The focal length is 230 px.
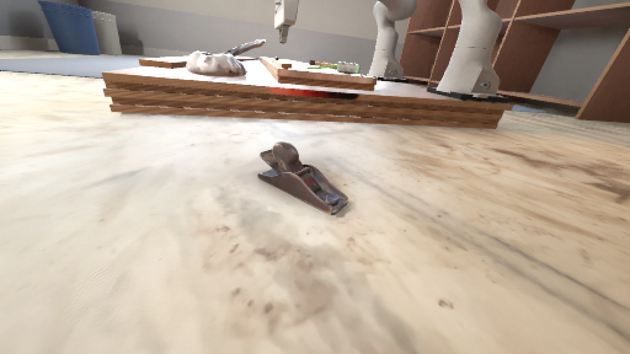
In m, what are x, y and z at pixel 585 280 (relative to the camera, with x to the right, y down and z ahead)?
(0.259, 0.100, 0.219)

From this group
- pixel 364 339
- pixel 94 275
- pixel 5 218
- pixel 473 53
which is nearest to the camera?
pixel 364 339

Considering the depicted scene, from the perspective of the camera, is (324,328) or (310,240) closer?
(324,328)

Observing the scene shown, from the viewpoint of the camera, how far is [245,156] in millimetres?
403

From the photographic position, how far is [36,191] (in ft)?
0.866

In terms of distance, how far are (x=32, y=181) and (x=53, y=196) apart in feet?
0.187

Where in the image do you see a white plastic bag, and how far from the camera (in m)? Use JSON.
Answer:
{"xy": [197, 63], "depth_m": 0.596}

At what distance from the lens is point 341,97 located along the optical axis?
639mm

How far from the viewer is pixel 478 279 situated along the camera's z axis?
0.207 m

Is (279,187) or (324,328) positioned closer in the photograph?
(324,328)

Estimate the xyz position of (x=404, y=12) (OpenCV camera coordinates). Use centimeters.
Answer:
(43.3, -79.7, 111.1)

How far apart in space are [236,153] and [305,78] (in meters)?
0.354

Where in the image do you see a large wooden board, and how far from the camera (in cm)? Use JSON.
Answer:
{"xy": [343, 78], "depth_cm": 67.4}

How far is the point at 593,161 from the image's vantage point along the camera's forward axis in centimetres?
60.0

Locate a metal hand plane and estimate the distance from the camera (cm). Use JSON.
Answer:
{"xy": [298, 178], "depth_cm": 28.3}

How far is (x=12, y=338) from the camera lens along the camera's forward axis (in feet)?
0.444

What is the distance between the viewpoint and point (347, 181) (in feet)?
1.165

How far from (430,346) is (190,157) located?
39.0cm

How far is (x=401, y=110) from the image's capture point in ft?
2.328

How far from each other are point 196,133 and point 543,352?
1.866ft
